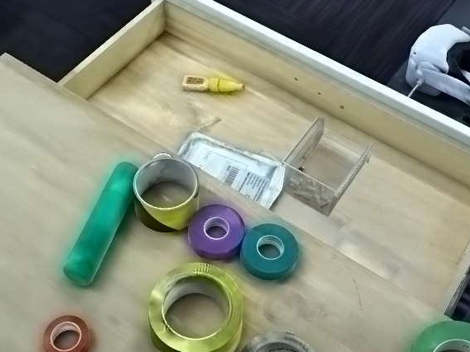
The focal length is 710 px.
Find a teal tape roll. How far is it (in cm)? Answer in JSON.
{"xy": [264, 267], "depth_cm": 88.8}
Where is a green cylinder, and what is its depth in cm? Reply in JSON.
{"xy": [96, 245], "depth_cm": 88.3}
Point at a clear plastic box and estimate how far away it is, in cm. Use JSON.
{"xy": [325, 163], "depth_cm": 120.7}
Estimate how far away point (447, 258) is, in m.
1.098
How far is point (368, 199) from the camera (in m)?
1.165
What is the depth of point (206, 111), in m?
1.280
